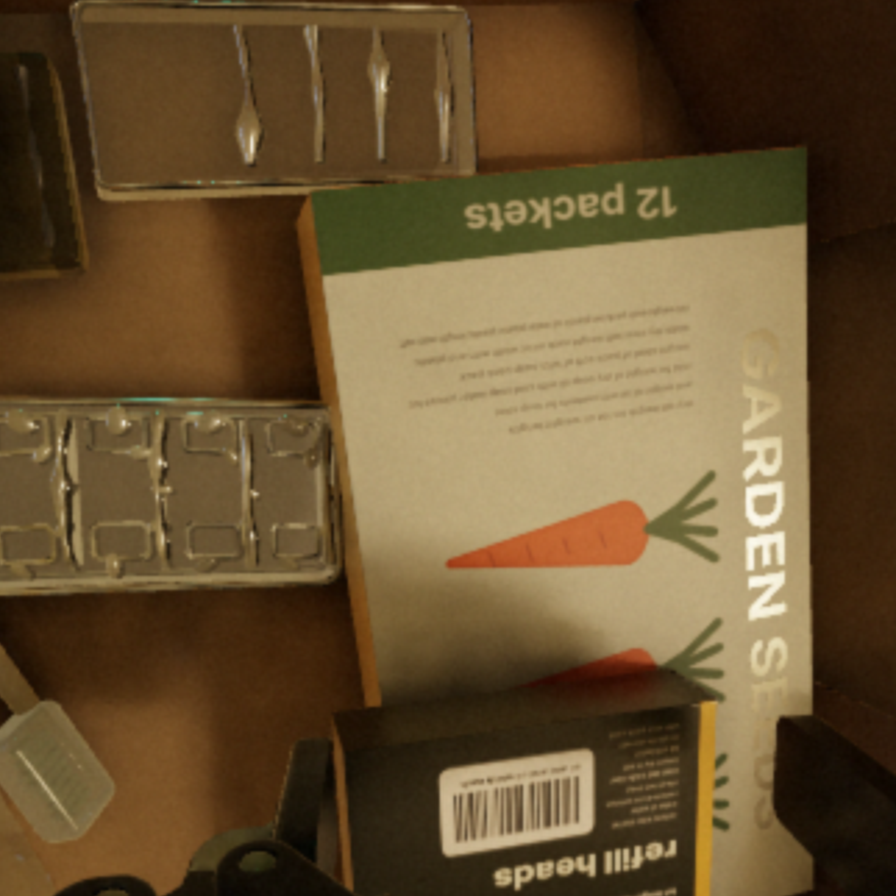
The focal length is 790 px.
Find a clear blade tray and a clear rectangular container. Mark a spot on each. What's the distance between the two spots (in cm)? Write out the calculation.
Clear blade tray: at (90, 466), depth ~ 17.0 cm
Clear rectangular container: at (221, 62), depth ~ 16.7 cm
Offset in the image plane ~ 9.0 cm
Depth offset = 17.0 - 16.7 = 0.3 cm
Straight-line distance = sqrt(offset in the image plane**2 + depth offset**2) = sqrt(9.0**2 + 0.3**2) = 9.0 cm
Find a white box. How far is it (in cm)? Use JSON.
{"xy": [507, 477], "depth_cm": 17.4}
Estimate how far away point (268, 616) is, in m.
0.201
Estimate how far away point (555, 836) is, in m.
0.171
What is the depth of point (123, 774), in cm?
19.9
